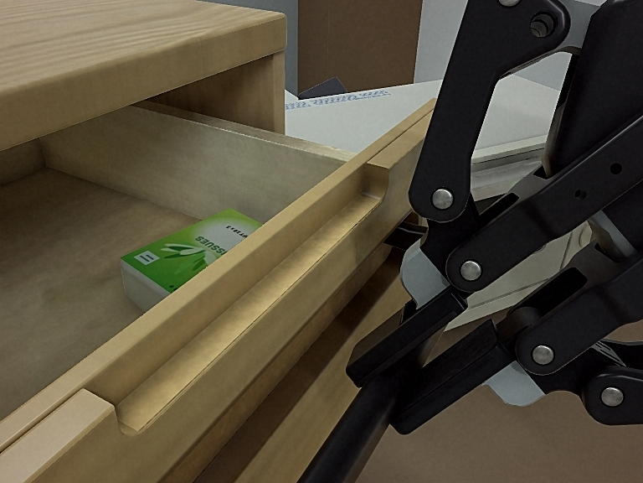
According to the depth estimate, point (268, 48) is 28.5 cm from the camera.
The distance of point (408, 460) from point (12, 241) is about 32.9 cm.
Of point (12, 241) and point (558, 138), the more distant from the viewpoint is point (12, 241).
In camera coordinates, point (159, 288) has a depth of 25.3 cm.
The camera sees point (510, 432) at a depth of 47.4 cm.
